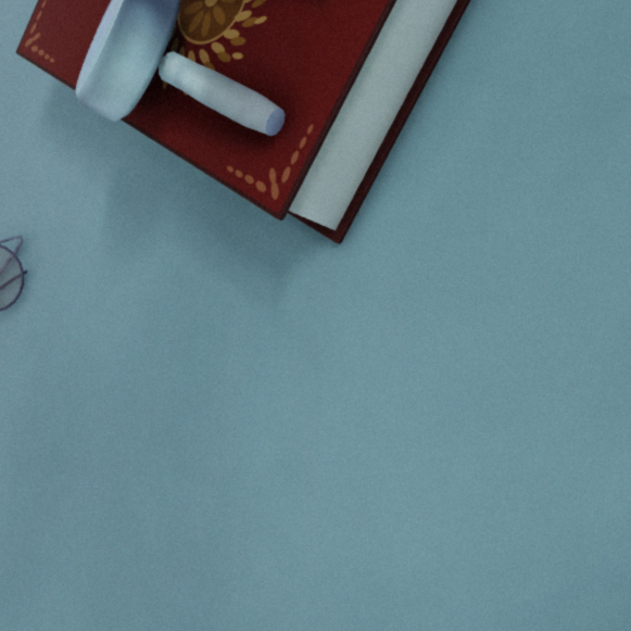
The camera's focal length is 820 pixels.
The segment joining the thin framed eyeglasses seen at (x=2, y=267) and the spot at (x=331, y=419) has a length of 0.30 m.
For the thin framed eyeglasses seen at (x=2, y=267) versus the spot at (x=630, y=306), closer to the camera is the spot at (x=630, y=306).
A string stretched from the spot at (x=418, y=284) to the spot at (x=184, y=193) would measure 0.18 m.
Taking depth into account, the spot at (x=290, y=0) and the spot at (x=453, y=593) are 0.29 m apart.
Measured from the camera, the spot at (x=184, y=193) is 0.50 m away.
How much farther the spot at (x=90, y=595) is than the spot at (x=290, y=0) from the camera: 0.09 m.
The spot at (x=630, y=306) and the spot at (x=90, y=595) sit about 0.35 m from each other.
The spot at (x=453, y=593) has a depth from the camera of 0.36 m.
